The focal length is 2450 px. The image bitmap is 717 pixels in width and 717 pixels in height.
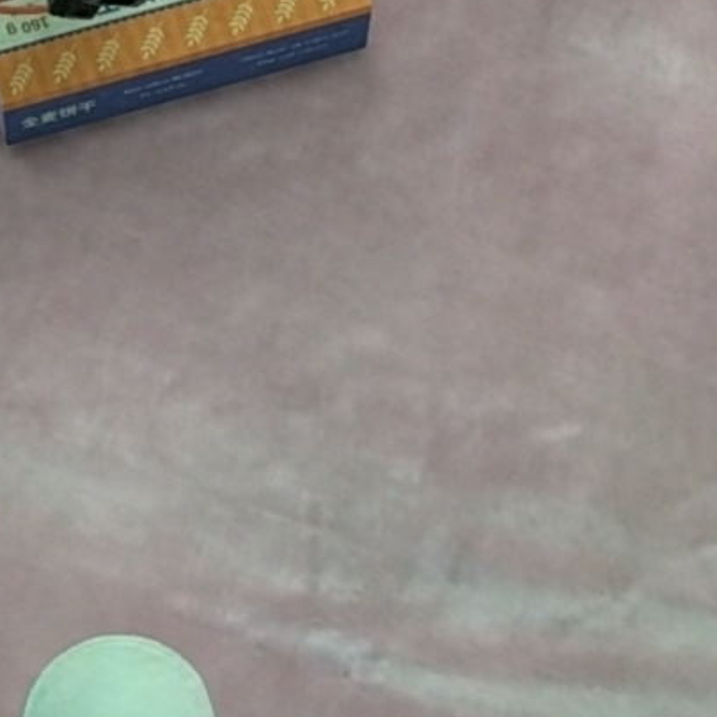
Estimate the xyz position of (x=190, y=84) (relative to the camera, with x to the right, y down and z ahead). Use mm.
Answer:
(-87, -143, 1274)

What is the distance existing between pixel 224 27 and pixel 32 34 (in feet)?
0.32

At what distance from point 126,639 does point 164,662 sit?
0.060 feet

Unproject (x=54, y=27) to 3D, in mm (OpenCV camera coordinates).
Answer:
(-155, -169, 1245)

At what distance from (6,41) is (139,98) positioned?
0.247 feet

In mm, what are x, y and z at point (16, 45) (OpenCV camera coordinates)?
(-173, -159, 1240)

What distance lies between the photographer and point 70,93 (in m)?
1.24

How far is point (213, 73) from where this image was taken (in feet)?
4.17

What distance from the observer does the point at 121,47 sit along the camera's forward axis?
124.3cm

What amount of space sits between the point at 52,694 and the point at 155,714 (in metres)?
0.04

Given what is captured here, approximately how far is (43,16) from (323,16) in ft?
0.47

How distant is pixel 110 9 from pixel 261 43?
7.9 cm

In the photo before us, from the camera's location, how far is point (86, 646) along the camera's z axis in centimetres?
101.5

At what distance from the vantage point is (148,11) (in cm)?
125.3

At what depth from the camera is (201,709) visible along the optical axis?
1009 mm

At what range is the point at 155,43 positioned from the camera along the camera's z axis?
124.6cm

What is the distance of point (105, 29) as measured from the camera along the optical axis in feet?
4.09

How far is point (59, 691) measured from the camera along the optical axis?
3.306 feet
